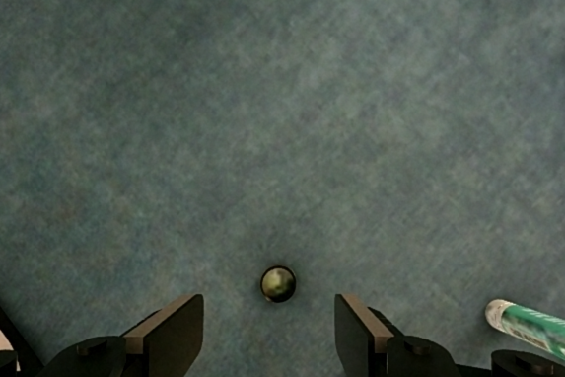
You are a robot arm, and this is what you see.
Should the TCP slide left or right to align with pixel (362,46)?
right
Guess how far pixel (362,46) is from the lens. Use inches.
8.9 inches
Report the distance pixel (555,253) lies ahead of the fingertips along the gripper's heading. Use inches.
4.8 inches
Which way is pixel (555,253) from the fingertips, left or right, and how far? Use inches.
right 9.7 inches
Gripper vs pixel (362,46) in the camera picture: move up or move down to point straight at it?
up
